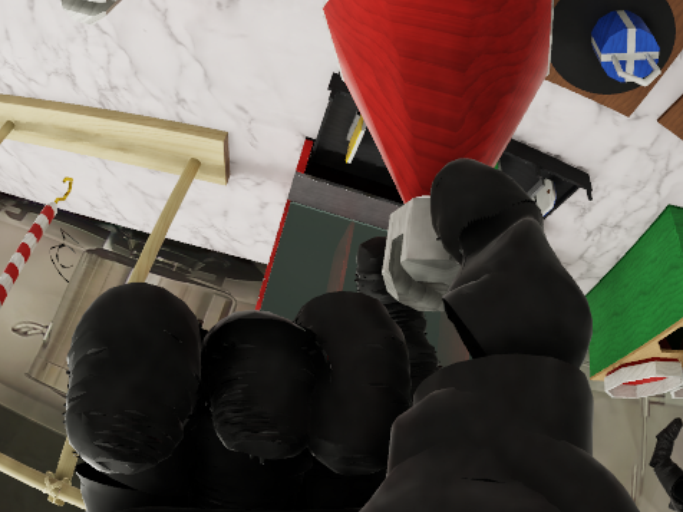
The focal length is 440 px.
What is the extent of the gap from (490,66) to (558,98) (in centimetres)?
23.2

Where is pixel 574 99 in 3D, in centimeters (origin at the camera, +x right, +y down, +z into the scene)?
(19.2, -12.6, 30.5)

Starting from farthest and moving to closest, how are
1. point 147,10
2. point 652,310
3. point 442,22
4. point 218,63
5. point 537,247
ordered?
point 652,310 → point 218,63 → point 147,10 → point 442,22 → point 537,247

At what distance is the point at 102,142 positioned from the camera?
42.8cm

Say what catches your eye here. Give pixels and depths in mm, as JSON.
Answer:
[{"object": "wooden rack", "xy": [145, 135], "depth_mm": 409}, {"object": "hat", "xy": [409, 53], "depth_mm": 128}, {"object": "blue present", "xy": [622, 58], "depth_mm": 232}]

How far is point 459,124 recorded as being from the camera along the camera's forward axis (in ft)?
0.396

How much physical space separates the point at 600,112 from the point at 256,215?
0.404 meters

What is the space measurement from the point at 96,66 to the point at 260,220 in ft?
0.900

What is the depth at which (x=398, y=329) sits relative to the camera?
0.076 meters

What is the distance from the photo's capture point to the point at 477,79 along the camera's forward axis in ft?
0.408

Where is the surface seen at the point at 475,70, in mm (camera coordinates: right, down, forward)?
(43, -58, 124)

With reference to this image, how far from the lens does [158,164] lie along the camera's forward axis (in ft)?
1.472

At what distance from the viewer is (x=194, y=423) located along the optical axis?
0.233 ft

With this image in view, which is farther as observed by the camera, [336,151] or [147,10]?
[336,151]

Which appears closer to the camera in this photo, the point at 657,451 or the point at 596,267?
the point at 657,451

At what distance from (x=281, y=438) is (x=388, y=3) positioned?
140 millimetres

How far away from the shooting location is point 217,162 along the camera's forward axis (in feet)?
1.418

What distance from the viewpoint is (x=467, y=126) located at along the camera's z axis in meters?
0.122
